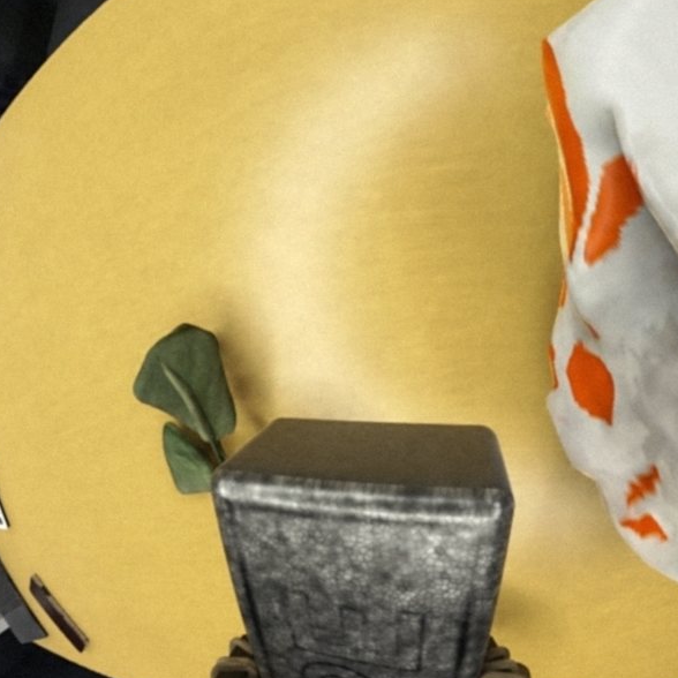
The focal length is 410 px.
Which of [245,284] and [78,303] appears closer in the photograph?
[245,284]

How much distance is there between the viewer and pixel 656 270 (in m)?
0.135

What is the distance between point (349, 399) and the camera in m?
0.272

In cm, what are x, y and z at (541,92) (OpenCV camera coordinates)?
(12.7, -16.5, 21.3)

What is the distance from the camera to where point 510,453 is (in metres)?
0.239

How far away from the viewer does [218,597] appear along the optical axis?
1.103ft

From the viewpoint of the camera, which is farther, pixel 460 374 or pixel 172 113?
pixel 172 113

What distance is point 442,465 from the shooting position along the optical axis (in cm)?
6.0

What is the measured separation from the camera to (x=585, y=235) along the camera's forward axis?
0.439ft

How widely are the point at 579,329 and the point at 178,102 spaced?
35.5cm

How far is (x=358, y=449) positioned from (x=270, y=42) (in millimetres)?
337

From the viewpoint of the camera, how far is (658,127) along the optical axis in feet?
0.310

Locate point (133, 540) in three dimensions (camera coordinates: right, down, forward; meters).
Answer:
(-0.228, 0.210, 0.369)

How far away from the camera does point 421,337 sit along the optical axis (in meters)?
0.253

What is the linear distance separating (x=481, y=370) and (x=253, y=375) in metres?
0.160

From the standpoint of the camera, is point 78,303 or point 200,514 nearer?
point 200,514

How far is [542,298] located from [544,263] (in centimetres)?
2.1
